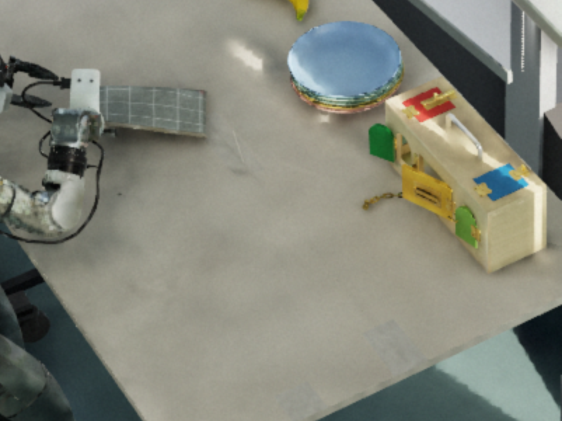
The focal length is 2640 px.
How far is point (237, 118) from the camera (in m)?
4.513
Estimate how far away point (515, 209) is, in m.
4.136
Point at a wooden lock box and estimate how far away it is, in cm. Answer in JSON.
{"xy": [454, 174], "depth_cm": 417.5}
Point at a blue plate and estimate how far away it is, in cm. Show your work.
Location: (377, 56)
Endpoints: (287, 59), (400, 59)
Apparent span = 400 - 287 = 113 px
Real span ≈ 19.4 cm
Distance from the camera = focal length × real span / apparent span = 2640 × 19.4 / 113 = 453.2 cm
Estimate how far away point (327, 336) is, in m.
4.130
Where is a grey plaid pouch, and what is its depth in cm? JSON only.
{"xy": [161, 104], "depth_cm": 450.4}
